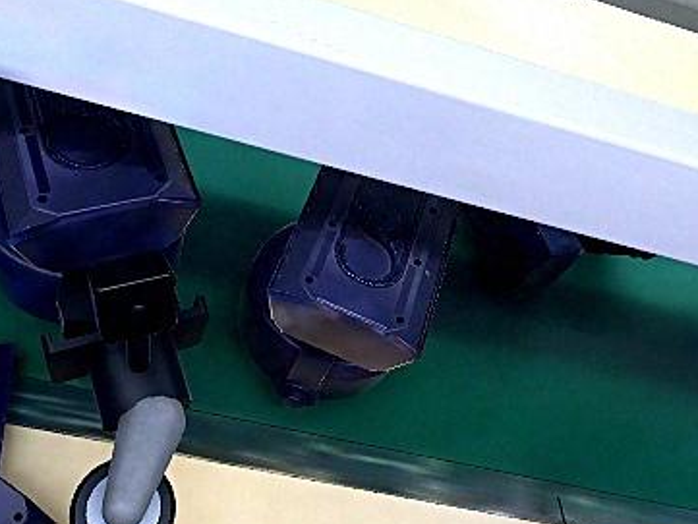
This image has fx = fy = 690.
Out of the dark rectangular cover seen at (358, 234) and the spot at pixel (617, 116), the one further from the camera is the dark rectangular cover seen at (358, 234).
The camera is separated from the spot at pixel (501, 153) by 0.273 m.
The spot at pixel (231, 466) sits 0.575 m from the camera.
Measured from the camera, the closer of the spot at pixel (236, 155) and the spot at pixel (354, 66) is the spot at pixel (354, 66).
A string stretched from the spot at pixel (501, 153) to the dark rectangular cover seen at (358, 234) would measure 0.229 m.
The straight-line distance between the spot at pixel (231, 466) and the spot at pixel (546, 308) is 0.383 m.
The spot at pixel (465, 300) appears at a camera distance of 0.734 m.
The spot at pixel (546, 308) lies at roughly 0.762 m from the camera.
